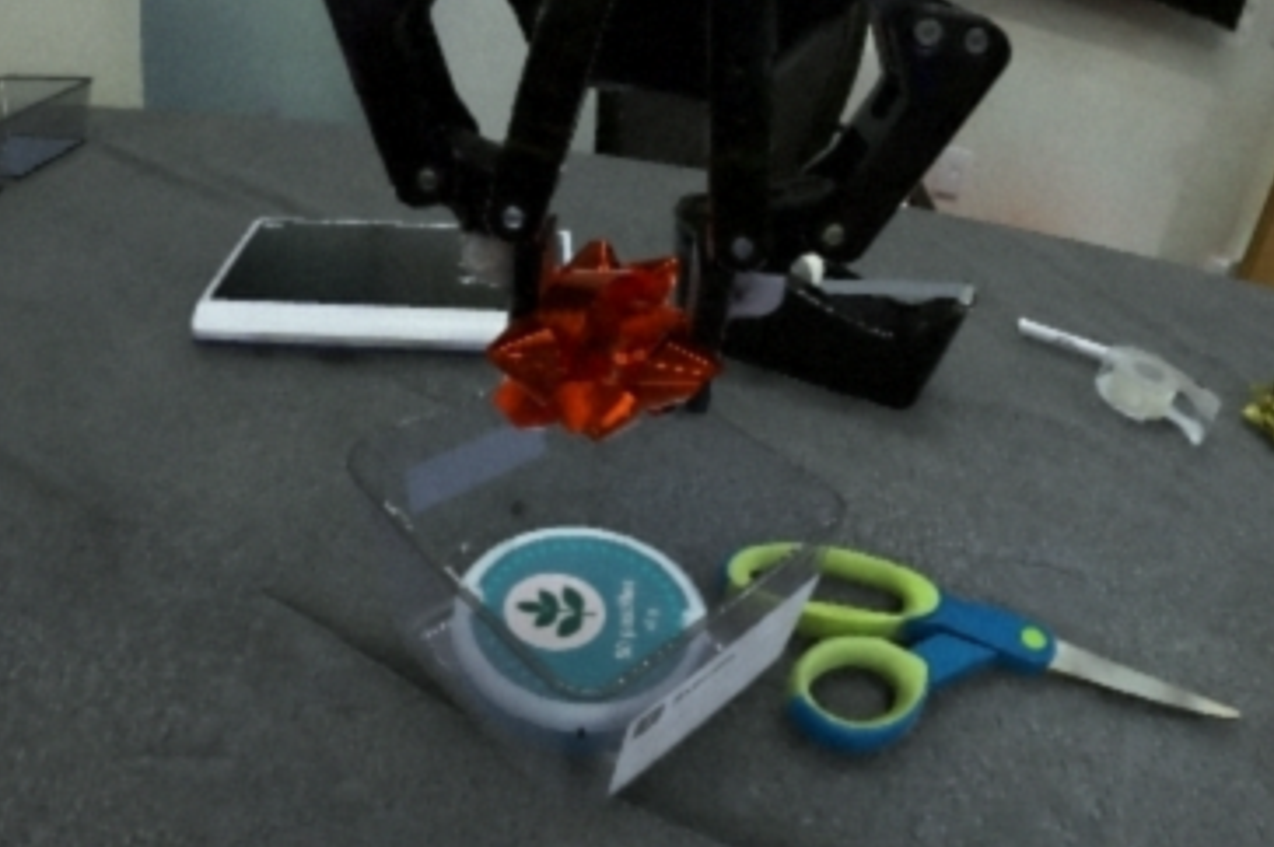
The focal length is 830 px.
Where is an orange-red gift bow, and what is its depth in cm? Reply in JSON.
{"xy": [624, 348], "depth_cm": 16.7}
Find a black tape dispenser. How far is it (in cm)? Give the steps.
Pixel: (897, 358)
Edges: (829, 388), (860, 277)
Apparent size = sqrt((860 - 829)**2 + (388 - 277)**2) = 115 px
Actual size ~ 5.8 cm
Depth = focal length * actual size / apparent size = 830 * 5.8 / 115 = 41.9 cm
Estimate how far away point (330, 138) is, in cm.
61.0
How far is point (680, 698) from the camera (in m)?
0.19
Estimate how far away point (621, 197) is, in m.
0.60
